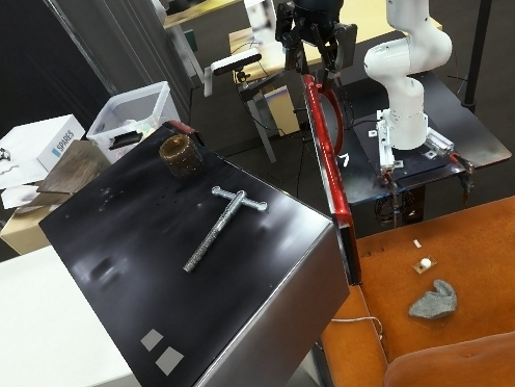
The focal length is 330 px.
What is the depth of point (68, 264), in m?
0.544
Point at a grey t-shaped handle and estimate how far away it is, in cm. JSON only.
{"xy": [227, 216], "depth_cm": 50.7}
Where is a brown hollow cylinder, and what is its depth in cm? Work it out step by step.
Location: (187, 152)
Endpoints: (164, 162), (193, 142)
Apparent size = √((193 − 164)² + (162 − 142)²) = 35 px
Real size ≈ 5.9 cm
Distance from the camera = focal length × real size / apparent size = 330 × 5.9 / 35 = 55.6 cm
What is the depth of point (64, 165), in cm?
148.2
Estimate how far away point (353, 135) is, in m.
1.454
